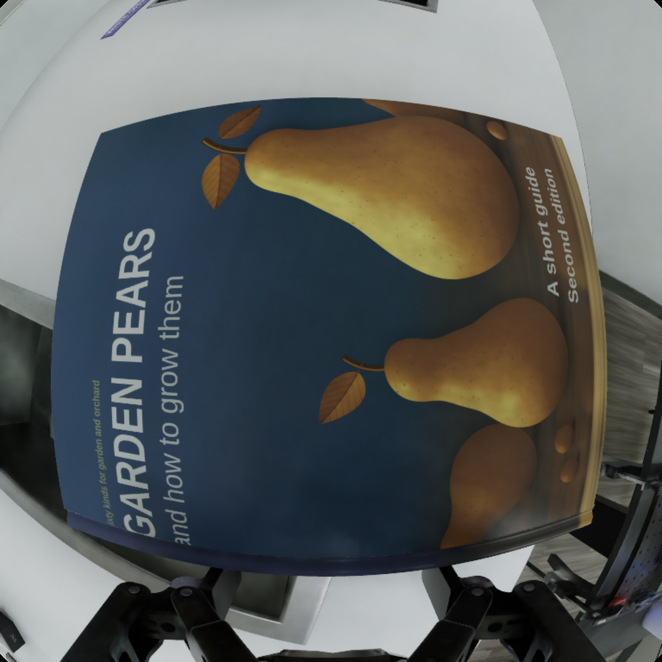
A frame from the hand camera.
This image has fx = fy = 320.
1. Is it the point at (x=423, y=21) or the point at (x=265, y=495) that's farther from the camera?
the point at (x=423, y=21)
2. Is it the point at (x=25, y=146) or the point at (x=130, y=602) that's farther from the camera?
the point at (x=25, y=146)
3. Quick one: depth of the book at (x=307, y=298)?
approximately 10.1 cm
